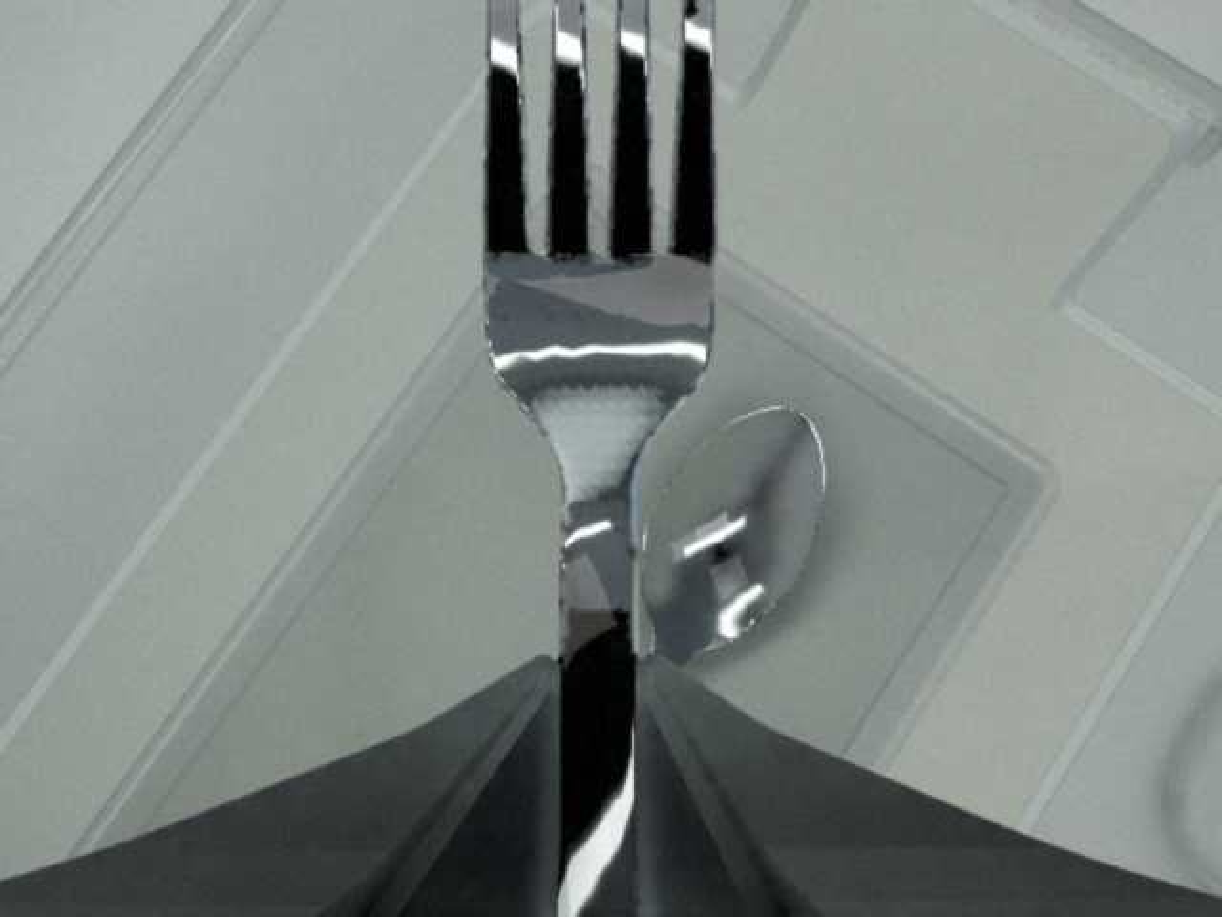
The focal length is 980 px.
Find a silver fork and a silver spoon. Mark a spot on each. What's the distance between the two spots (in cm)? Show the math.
Silver fork: pixel (634, 350), depth ≈ 10.5 cm
Silver spoon: pixel (728, 528), depth ≈ 24.6 cm
Gap across the image ≈ 3.9 cm
Depth gap = 24.6 − 10.5 = 14.1 cm
Straight-line distance = √(gap across the image² + depth gap²) = √(3.9² + 14.1²) = 14.6 cm
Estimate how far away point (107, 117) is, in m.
0.266
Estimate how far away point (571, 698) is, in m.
0.092
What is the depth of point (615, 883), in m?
0.092
